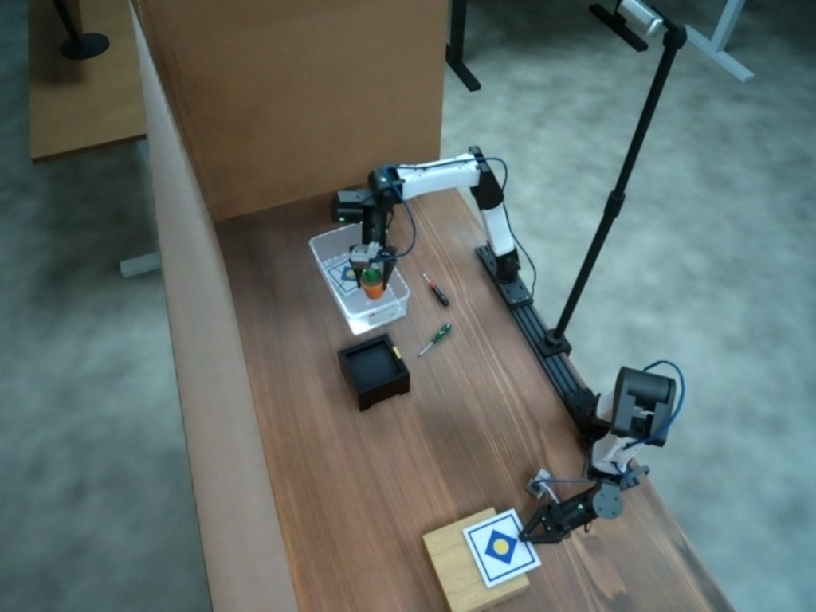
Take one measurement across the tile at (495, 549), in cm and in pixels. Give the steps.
Real size ≈ 10.2 cm
Endpoints: (474, 559), (519, 539)
Apparent size = sqrt((519 - 474)^2 + (559 - 539)^2) = 49 px
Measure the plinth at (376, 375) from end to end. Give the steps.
Real size ≈ 15.7 cm
Endpoints: (362, 341), (386, 399)
Apparent size = sqrt((386 - 362)^2 + (399 - 341)^2) = 63 px
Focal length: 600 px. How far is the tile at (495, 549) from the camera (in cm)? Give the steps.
Depth = focal length * real size / apparent size = 600 * 10.2 / 49 = 124.9 cm
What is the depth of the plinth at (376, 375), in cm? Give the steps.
Depth = focal length * real size / apparent size = 600 * 15.7 / 63 = 149.5 cm
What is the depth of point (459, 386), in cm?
153.0
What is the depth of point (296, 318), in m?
1.661
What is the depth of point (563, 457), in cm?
141.3
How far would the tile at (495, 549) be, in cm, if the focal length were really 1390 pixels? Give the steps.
Depth = focal length * real size / apparent size = 1390 * 10.2 / 49 = 289.3 cm
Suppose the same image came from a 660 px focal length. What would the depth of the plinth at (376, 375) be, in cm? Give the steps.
Depth = focal length * real size / apparent size = 660 * 15.7 / 63 = 164.5 cm
